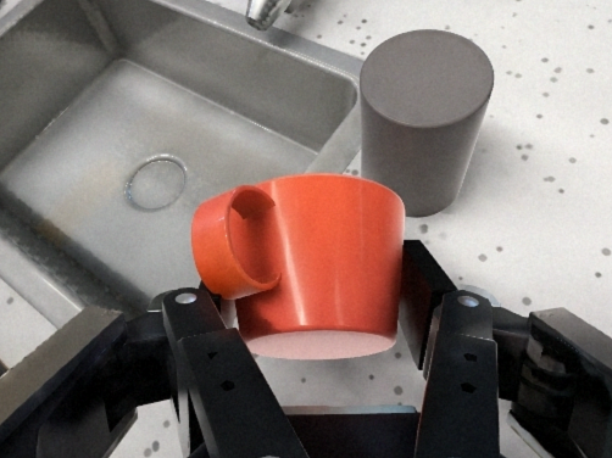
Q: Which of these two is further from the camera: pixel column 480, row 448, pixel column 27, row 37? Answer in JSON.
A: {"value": "pixel column 27, row 37"}
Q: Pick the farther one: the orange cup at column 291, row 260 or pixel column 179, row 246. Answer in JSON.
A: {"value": "pixel column 179, row 246"}
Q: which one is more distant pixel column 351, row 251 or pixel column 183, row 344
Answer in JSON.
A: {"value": "pixel column 351, row 251"}
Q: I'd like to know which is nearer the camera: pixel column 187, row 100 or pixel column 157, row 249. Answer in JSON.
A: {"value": "pixel column 157, row 249"}
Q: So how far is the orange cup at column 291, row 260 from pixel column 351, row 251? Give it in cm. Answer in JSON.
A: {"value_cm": 1.6}
